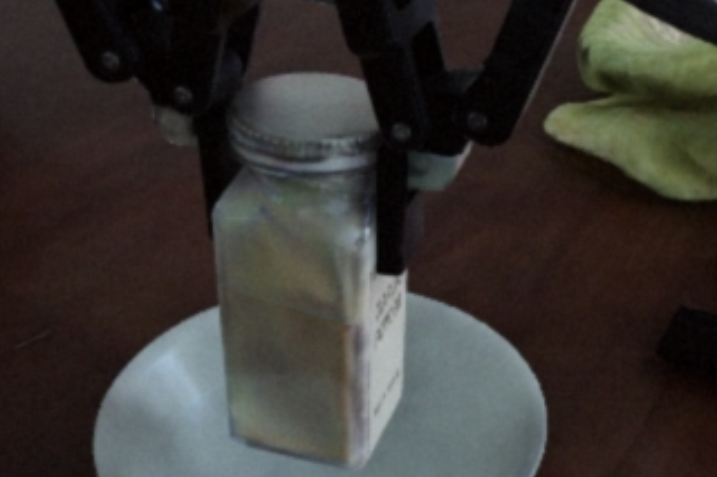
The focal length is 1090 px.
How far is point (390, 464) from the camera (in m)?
0.365
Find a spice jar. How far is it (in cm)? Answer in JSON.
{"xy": [341, 343], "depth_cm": 28.7}
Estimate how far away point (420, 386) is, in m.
0.383
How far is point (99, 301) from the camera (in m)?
0.434
